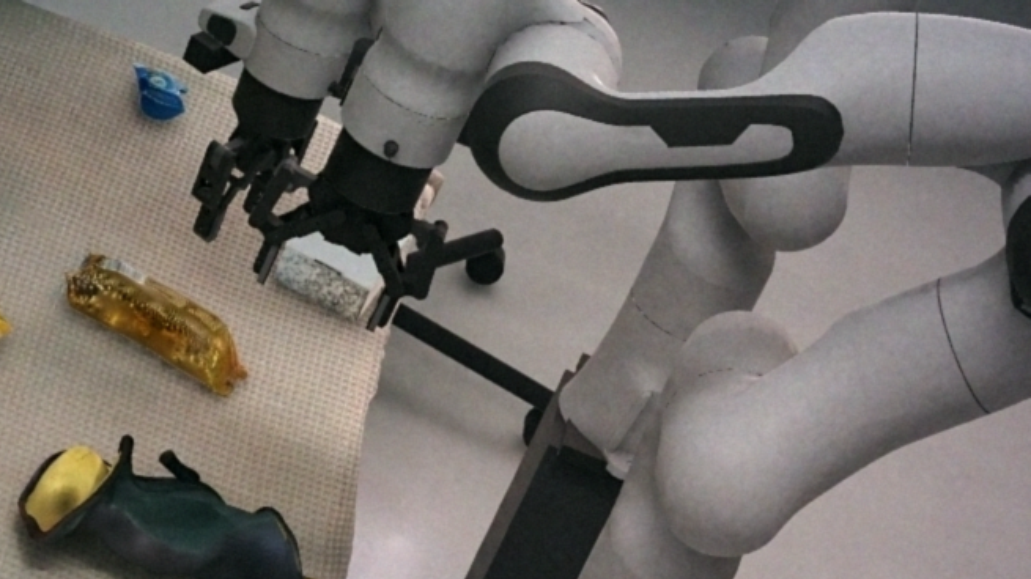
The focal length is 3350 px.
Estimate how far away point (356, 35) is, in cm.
286.4
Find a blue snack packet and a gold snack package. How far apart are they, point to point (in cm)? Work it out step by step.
Blue snack packet: pixel (153, 101), depth: about 331.2 cm
Gold snack package: pixel (114, 285), depth: about 298.9 cm
Offset across the image: about 19.9 cm
Depth offset = 331.2 - 298.9 = 32.3 cm
Total distance = sqrt(offset across the image^2 + depth offset^2) = sqrt(19.9^2 + 32.3^2) = 37.9 cm
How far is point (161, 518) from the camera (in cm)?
273.6
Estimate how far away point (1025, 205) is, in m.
2.38
